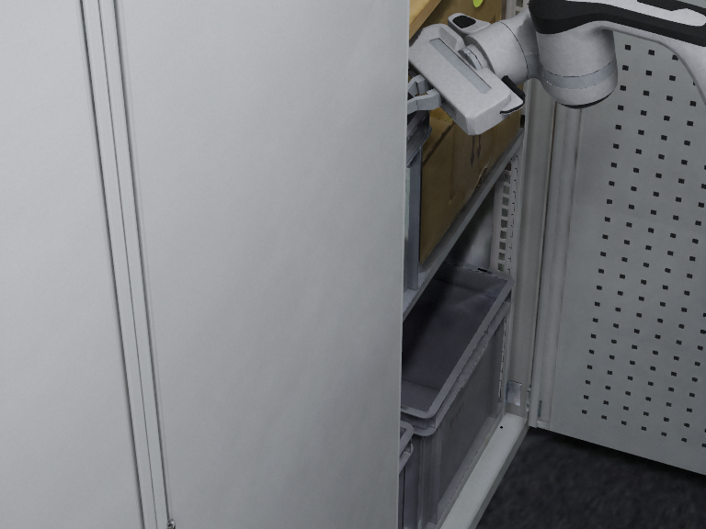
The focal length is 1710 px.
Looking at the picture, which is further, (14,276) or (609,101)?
(609,101)

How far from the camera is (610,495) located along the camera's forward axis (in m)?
3.202

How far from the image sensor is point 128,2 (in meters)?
1.410

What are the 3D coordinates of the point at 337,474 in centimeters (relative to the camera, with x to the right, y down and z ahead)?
(-2.0, 28.1, 228.6)

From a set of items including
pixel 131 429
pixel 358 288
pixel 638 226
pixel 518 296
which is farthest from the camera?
pixel 518 296

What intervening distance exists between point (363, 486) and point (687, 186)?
2.607 feet

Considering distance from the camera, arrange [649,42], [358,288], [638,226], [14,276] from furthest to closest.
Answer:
[638,226]
[649,42]
[358,288]
[14,276]

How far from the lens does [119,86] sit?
1.437m

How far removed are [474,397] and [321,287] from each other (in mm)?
1115

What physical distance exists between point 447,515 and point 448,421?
239 mm

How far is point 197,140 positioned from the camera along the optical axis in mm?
1603

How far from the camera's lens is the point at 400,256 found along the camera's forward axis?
7.479 feet

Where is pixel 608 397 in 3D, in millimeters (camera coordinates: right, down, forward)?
(471, 245, 3154)

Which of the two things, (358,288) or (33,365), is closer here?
(33,365)

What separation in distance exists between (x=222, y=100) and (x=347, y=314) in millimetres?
572

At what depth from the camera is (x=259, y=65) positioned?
5.542 feet

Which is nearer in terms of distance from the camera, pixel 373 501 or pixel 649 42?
pixel 373 501

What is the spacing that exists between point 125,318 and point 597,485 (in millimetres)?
1822

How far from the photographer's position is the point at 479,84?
219.0cm

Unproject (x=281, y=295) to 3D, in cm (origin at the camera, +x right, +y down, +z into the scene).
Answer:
(-8.0, 3.5, 191.6)

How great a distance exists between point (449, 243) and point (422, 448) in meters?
0.408

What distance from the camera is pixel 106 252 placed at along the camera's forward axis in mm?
1496

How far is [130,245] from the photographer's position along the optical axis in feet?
5.034
